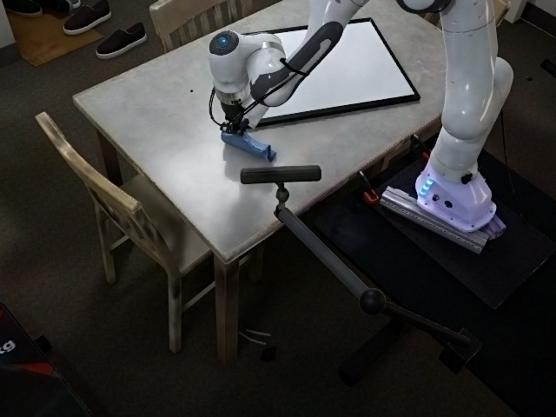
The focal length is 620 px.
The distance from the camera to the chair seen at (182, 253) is 6.4 feet.
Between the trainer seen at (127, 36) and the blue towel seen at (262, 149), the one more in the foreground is the blue towel.
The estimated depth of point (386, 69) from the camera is 6.8 feet.
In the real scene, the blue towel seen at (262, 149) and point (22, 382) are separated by 3.0 feet, point to point.
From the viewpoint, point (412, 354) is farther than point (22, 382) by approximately 1.9 feet.
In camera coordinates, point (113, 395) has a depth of 7.0 feet.
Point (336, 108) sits 6.3 feet from the camera.
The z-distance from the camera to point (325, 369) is 7.3 feet.
